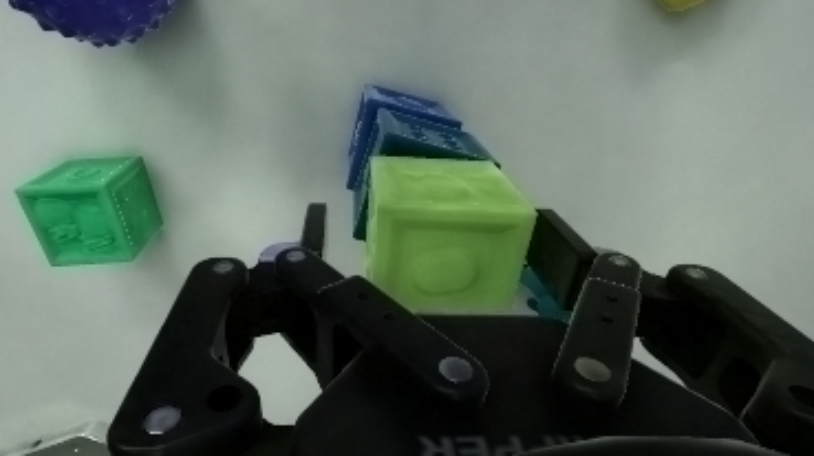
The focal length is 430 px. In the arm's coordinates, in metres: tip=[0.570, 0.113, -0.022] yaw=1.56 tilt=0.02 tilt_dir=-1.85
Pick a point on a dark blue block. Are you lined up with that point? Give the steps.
Dark blue block: at (387, 131)
Where the gripper would land: (416, 195)
Gap right in the picture ≈ -0.014 m
Gap up in the picture ≈ 0.027 m
Picture right, in the arm's axes = (cos(yaw), sin(yaw)) = (cos(1.56), sin(1.56)) = (0.011, 1.000)
Picture up, in the arm's axes = (-sin(yaw), cos(yaw)) = (-1.000, 0.011)
Move = gap right · picture right + gap up · picture up = -0.014 · (0.011, 1.000) + 0.027 · (-1.000, 0.011) = (-0.027, -0.014) m
New position = tip + move = (0.570, 0.113) + (-0.027, -0.014) = (0.543, 0.099) m
Distance to move = √((-0.027)² + (-0.014)²) = 0.030 m
Lined up (within 0.02 m)? 0.030 ≥ 0.02, so no
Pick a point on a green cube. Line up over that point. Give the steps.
Green cube: at (82, 230)
Where the gripper would land: (416, 195)
Gap right in the picture ≈ -0.193 m
Gap up in the picture ≈ -0.053 m
Picture right, in the arm's axes = (cos(yaw), sin(yaw)) = (cos(1.56), sin(1.56)) = (0.011, 1.000)
Picture up, in the arm's axes = (-sin(yaw), cos(yaw)) = (-1.000, 0.011)
Move = gap right · picture right + gap up · picture up = -0.193 · (0.011, 1.000) + (-0.053) · (-1.000, 0.011) = (0.051, -0.194) m
New position = tip + move = (0.570, 0.113) + (0.051, -0.194) = (0.621, -0.081) m
Distance to move = √(0.051² + (-0.194)²) = 0.201 m
Lined up before the move (within 0.02 m)? 0.201 ≥ 0.02, so no
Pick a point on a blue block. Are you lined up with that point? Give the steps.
Blue block: at (354, 166)
Where the gripper would land: (416, 195)
Gap right in the picture ≈ -0.028 m
Gap up in the picture ≈ -0.006 m (as if seen from straight overhead; perspective puts the point's pixel above the landing spot)
Picture right, in the arm's axes = (cos(yaw), sin(yaw)) = (cos(1.56), sin(1.56)) = (0.011, 1.000)
Picture up, in the arm's axes = (-sin(yaw), cos(yaw)) = (-1.000, 0.011)
Move = gap right · picture right + gap up · picture up = -0.028 · (0.011, 1.000) + (-0.006) · (-1.000, 0.011) = (0.006, -0.028) m
New position = tip + move = (0.570, 0.113) + (0.006, -0.028) = (0.576, 0.085) m
Distance to move = √(0.006² + (-0.028)²) = 0.029 m
Lined up (within 0.02 m)? 0.029 ≥ 0.02, so no
